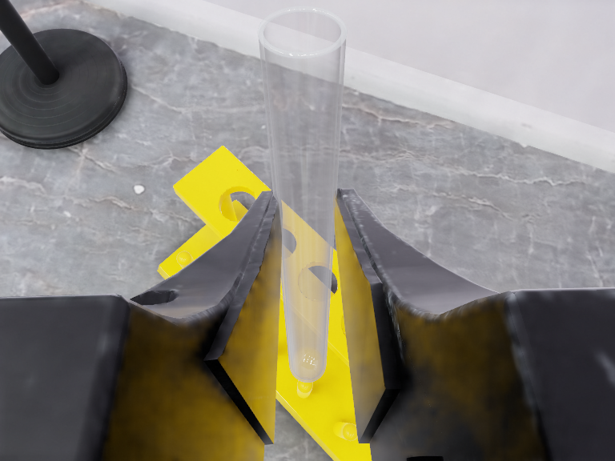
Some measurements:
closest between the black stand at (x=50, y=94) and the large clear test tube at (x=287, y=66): The large clear test tube.
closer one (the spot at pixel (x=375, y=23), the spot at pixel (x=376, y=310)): The spot at pixel (x=376, y=310).
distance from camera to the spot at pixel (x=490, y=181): 391 millimetres.
